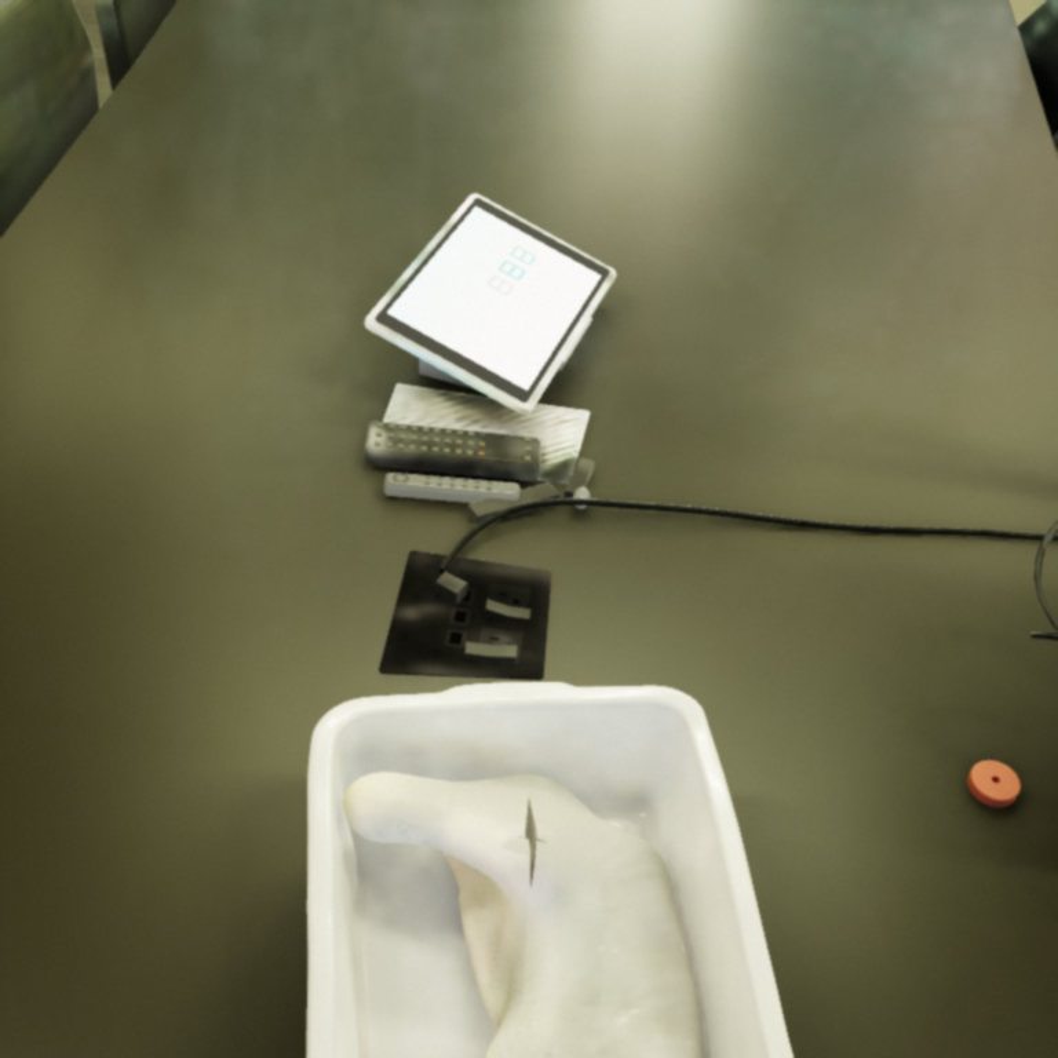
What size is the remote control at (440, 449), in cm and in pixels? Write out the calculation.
True span ≈ 16.1 cm
Edge pixels: (365, 442), (541, 459)
Span in pixels = √((541 − 365)² + (459 − 442)²) = 177 px
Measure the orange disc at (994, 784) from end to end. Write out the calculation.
True span ≈ 3.7 cm
Edge pixels: (970, 772), (1017, 796)
Span in pixels = √((1017 − 970)² + (796 − 772)²) = 53 px
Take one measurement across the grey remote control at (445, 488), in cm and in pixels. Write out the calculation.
True span ≈ 11.9 cm
Edge pixels: (384, 483), (519, 495)
Span in pixels = √((519 − 384)² + (495 − 483)²) = 136 px
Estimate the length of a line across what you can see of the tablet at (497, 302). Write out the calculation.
True span ≈ 17.5 cm
Edge pixels: (416, 257), (572, 344)
Span in pixels = √((572 − 416)² + (344 − 257)²) = 179 px
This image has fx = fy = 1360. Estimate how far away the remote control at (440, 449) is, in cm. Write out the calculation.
Depth = focal length × true span / span in pixels = 1360 × 16.1 / 177 = 123.7 cm
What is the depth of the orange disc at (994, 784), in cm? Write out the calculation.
Depth = focal length × true span / span in pixels = 1360 × 3.7 / 53 = 94.9 cm
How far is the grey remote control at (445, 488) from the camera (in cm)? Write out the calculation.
Depth = focal length × true span / span in pixels = 1360 × 11.9 / 136 = 119.0 cm
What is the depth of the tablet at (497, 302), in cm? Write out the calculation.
Depth = focal length × true span / span in pixels = 1360 × 17.5 / 179 = 133.0 cm
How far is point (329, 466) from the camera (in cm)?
123.7
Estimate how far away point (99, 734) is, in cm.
100.5
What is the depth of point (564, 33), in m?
1.935
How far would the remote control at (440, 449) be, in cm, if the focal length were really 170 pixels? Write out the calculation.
Depth = focal length × true span / span in pixels = 170 × 16.1 / 177 = 15.5 cm
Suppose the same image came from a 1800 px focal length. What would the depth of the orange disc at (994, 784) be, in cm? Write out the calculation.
Depth = focal length × true span / span in pixels = 1800 × 3.7 / 53 = 125.7 cm
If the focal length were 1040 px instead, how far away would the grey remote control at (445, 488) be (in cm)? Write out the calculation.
Depth = focal length × true span / span in pixels = 1040 × 11.9 / 136 = 91.0 cm
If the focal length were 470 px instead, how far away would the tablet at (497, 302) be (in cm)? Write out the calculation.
Depth = focal length × true span / span in pixels = 470 × 17.5 / 179 = 45.9 cm
